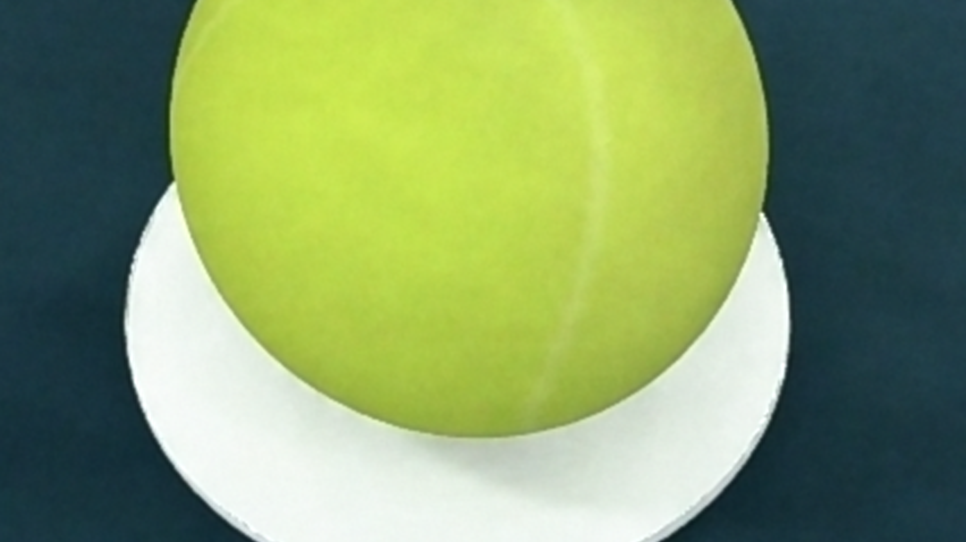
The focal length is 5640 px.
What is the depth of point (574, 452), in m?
0.60
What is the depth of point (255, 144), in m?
0.56
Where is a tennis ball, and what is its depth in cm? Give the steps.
Position in the image: (422, 139)
Opposite edges: (170, 136), (768, 136)
Size in pixels = 768 - 170 = 598 px
Physical size ≈ 6.1 cm
Distance from the camera = focal length * physical size / size in pixels = 5640 * 6.1 / 598 = 57.5 cm
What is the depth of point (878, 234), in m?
0.63
